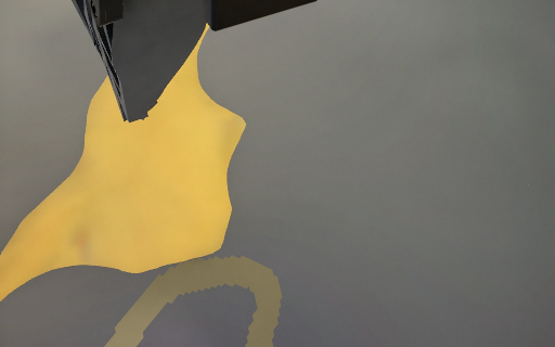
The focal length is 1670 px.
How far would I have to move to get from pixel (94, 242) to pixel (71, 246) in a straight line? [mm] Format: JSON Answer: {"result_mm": 7}
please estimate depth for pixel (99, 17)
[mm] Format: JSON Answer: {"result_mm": 375}
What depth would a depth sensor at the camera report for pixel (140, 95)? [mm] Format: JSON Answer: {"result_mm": 427}
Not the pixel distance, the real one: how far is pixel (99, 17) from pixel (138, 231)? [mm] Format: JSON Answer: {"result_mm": 97}
